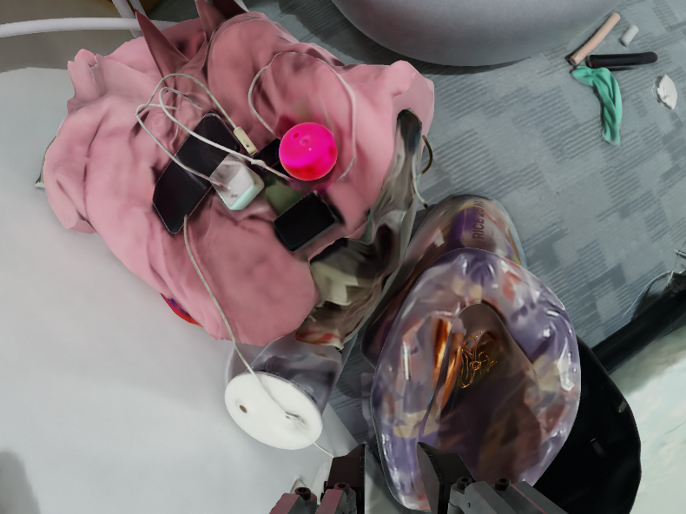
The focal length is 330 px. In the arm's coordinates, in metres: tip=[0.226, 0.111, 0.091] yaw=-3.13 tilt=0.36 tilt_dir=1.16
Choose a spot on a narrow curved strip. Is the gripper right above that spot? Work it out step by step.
Narrow curved strip: pixel (455, 369)
Where the gripper would land: (407, 326)
Error right in the image ~ 0.072 m
Error up in the image ~ -0.112 m
Image right, in the arm's axes = (cos(yaw), sin(yaw)) = (cos(-3.13), sin(-3.13)) = (-1.000, -0.012)
Image up, in the arm's axes = (-sin(yaw), cos(yaw)) = (0.012, -1.000)
Move = error right * image right + error up * image up = 0.072 * (-1.000, -0.012) + (-0.112) * (0.012, -1.000) = (-0.073, 0.111) m
Target = tip + move = (0.226, 0.111) + (-0.073, 0.111) = (0.153, 0.222) m
Length of the move = sqrt((-0.073)**2 + 0.111**2) = 0.133 m
Lined up (within 0.02 m)? 0.133 >= 0.02, so no
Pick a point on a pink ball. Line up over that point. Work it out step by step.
Pink ball: pixel (315, 148)
Where the gripper would land: (407, 326)
Error right in the image ~ -0.080 m
Error up in the image ~ 0.173 m
Image right, in the arm's axes = (cos(yaw), sin(yaw)) = (cos(-3.13), sin(-3.13)) = (-1.000, -0.012)
Image up, in the arm's axes = (-sin(yaw), cos(yaw)) = (0.012, -1.000)
Move = error right * image right + error up * image up = -0.080 * (-1.000, -0.012) + 0.173 * (0.012, -1.000) = (0.082, -0.172) m
Target = tip + move = (0.226, 0.111) + (0.082, -0.172) = (0.308, -0.061) m
Length of the move = sqrt(0.082**2 + (-0.172)**2) = 0.191 m
Lined up before moving (within 0.02 m)? 0.191 >= 0.02, so no
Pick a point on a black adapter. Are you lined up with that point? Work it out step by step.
Black adapter: pixel (316, 214)
Where the gripper would land: (407, 326)
Error right in the image ~ -0.089 m
Error up in the image ~ 0.114 m
Image right, in the arm's axes = (cos(yaw), sin(yaw)) = (cos(-3.13), sin(-3.13)) = (-1.000, -0.012)
Image up, in the arm's axes = (-sin(yaw), cos(yaw)) = (0.012, -1.000)
Move = error right * image right + error up * image up = -0.089 * (-1.000, -0.012) + 0.114 * (0.012, -1.000) = (0.090, -0.113) m
Target = tip + move = (0.226, 0.111) + (0.090, -0.113) = (0.316, -0.002) m
Length of the move = sqrt(0.090**2 + (-0.113)**2) = 0.144 m
Lined up (within 0.02 m)? 0.144 >= 0.02, so no
